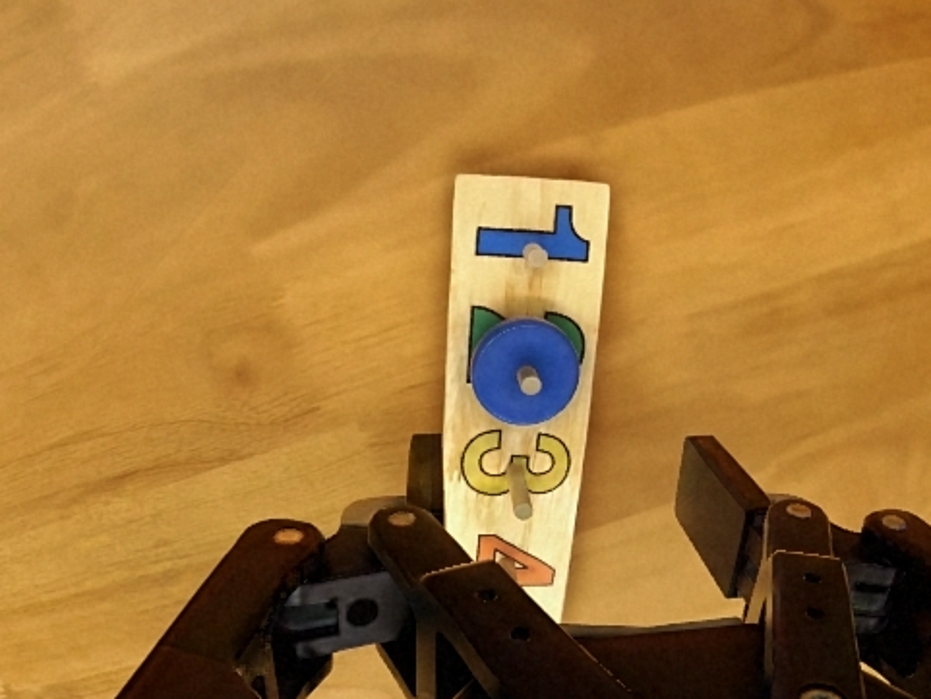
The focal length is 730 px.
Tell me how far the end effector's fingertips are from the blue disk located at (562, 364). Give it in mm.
Approx. 84 mm.
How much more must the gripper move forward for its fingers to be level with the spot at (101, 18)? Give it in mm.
Approx. 103 mm.
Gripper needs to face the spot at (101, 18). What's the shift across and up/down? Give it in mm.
Left: 150 mm, up: 129 mm.
